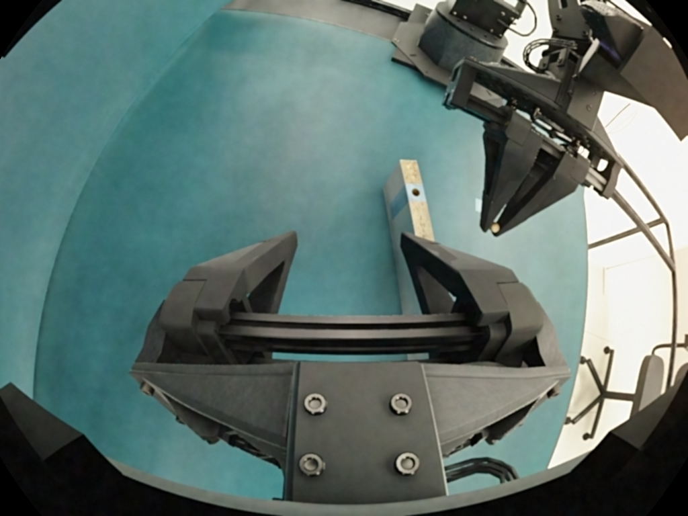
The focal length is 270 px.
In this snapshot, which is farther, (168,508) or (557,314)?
(557,314)

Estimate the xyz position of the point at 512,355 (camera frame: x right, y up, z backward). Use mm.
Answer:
(63, -36, -84)

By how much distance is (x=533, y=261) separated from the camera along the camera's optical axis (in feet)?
0.977

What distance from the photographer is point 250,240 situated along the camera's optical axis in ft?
0.810

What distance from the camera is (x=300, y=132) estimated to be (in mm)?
282

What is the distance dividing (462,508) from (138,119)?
42.8 cm

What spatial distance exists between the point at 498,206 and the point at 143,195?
1.117 feet

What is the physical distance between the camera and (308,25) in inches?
12.12

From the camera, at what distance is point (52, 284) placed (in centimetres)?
19.3

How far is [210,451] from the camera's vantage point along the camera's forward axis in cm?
19.5

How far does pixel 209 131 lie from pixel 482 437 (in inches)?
13.63

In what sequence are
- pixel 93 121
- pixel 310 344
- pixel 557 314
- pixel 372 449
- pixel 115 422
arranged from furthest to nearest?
pixel 557 314, pixel 93 121, pixel 115 422, pixel 310 344, pixel 372 449

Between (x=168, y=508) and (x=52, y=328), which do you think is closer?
(x=168, y=508)

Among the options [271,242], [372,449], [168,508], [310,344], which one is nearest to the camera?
[168,508]

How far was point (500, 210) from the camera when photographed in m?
0.182

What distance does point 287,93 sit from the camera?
29.3cm

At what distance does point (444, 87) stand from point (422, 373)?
15.97 inches

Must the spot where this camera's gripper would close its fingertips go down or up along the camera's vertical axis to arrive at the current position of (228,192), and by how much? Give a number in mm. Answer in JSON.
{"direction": "up", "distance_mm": 57}

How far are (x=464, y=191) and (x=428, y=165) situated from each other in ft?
0.175

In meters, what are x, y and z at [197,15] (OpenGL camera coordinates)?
(-0.231, 0.383, -0.265)

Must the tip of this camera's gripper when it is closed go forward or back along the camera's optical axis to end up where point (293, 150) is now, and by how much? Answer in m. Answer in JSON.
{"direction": "forward", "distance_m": 0.111}

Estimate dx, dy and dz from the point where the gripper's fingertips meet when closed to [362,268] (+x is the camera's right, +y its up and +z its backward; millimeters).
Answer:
(15, -19, -94)

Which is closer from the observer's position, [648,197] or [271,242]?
[271,242]

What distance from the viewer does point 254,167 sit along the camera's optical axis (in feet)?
0.865

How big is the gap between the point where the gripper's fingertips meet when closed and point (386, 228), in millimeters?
117

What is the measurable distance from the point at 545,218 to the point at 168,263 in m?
0.476

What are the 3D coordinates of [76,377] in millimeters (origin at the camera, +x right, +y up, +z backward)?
(-298, -133, -178)
